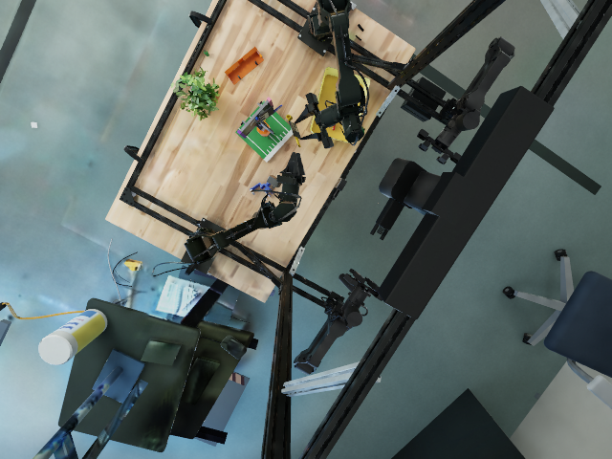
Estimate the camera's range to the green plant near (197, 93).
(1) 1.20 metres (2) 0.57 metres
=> 1
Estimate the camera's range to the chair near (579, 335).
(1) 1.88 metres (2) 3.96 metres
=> 1
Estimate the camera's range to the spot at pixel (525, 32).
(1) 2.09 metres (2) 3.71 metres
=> 1
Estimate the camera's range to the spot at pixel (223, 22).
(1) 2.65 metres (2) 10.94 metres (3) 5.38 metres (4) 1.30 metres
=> 4
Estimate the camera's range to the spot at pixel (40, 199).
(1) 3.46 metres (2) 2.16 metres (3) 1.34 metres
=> 2
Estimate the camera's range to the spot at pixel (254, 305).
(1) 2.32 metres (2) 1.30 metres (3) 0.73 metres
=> 1
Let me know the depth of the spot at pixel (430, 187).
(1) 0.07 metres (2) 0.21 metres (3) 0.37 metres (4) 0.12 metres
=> 3
